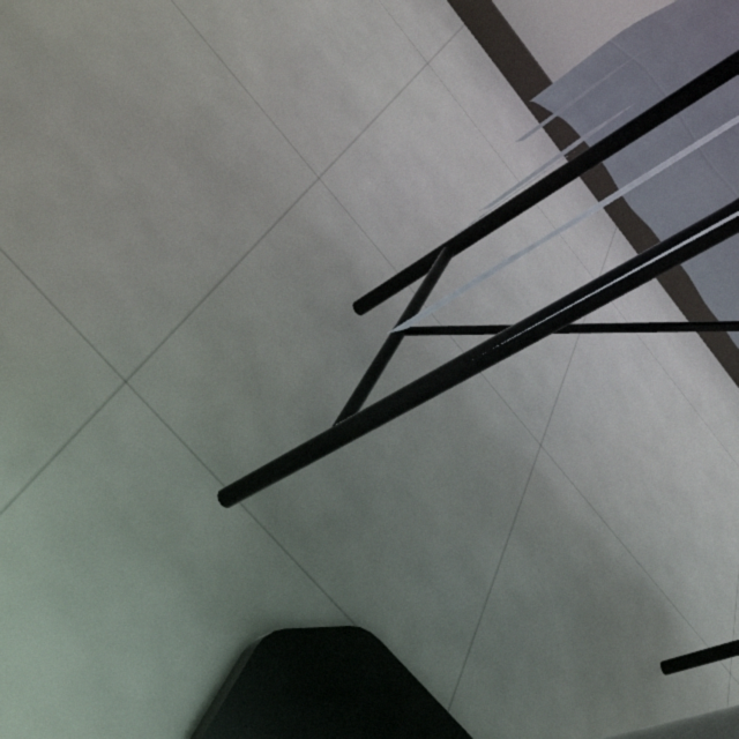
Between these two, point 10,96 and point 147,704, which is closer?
point 147,704

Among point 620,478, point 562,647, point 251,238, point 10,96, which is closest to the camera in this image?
point 10,96

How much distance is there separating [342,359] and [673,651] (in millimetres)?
841

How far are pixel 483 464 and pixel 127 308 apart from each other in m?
0.662

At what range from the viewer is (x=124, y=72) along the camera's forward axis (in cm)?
142.4

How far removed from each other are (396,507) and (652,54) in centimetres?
68.9

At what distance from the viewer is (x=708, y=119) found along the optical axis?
133.6cm

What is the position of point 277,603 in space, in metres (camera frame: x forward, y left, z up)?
(1.215, 0.109, -0.277)

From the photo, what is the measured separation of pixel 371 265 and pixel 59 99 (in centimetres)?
55.7

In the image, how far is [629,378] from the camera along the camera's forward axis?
217.5 cm

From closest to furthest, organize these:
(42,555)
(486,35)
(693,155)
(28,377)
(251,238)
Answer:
(42,555), (28,377), (693,155), (251,238), (486,35)

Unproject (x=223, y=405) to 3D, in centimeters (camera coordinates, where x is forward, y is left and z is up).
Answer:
(128.9, 18.3, -4.6)

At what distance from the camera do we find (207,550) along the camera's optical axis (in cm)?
117.4

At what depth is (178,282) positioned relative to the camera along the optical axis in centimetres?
132.5

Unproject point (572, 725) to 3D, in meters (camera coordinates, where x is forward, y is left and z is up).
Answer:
(1.522, -0.300, -0.528)

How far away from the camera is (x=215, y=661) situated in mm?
1117

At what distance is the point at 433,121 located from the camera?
2.028 m

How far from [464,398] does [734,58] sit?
0.696 metres

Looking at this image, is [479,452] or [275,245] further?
[479,452]

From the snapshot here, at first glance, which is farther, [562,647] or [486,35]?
[486,35]

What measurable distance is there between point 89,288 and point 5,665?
1.492 ft

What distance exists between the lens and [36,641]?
0.980 m

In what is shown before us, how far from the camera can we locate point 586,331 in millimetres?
1196
